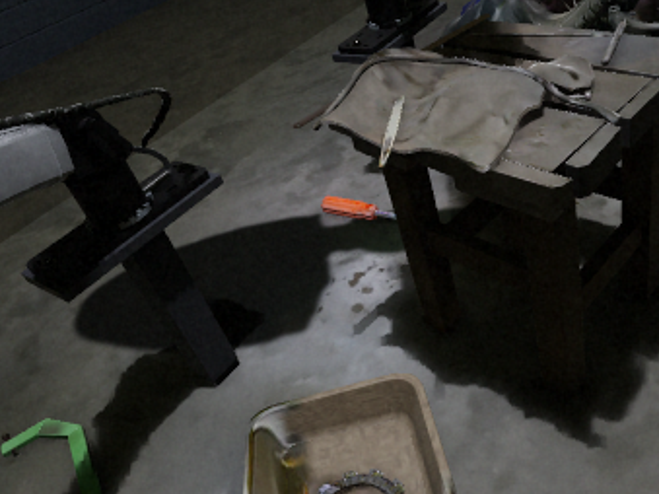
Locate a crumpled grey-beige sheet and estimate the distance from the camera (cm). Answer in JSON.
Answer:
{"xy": [465, 121], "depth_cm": 51.7}

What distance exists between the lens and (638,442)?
1.950 feet

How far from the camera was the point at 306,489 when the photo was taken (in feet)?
2.226

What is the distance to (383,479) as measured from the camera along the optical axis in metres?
0.653

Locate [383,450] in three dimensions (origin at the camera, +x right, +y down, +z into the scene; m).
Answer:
(0.063, 0.224, 0.683)

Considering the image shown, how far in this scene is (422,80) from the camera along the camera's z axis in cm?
59.0

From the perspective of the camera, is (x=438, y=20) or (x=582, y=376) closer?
(x=582, y=376)

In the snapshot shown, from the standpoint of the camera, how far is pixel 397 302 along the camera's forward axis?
856mm

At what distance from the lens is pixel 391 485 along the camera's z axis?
2.093 feet

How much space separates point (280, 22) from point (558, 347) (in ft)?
5.492

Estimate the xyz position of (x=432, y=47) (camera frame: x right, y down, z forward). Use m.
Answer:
(0.120, -0.230, 0.687)

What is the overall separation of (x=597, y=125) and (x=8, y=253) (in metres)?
1.169

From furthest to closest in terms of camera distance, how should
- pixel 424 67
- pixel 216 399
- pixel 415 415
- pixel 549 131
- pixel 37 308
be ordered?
1. pixel 37 308
2. pixel 216 399
3. pixel 415 415
4. pixel 424 67
5. pixel 549 131

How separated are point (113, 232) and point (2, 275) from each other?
0.669m

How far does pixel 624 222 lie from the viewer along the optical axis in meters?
0.659

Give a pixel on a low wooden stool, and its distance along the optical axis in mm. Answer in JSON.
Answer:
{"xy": [551, 183], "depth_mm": 431}

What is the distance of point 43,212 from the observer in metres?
1.385

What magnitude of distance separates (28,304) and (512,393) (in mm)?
842

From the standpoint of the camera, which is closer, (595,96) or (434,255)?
(595,96)
